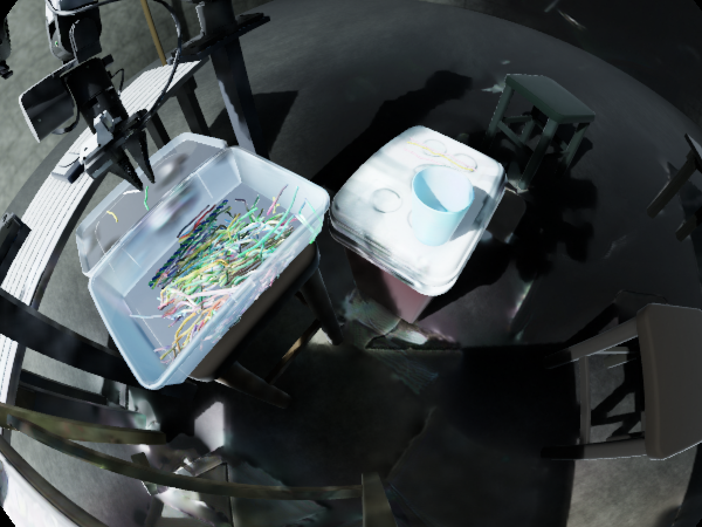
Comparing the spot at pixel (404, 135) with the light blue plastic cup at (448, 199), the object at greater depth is the spot at pixel (404, 135).
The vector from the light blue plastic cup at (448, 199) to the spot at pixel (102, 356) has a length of 56.0 centimeters.
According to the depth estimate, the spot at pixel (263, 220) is 35.9 centimeters from the camera.
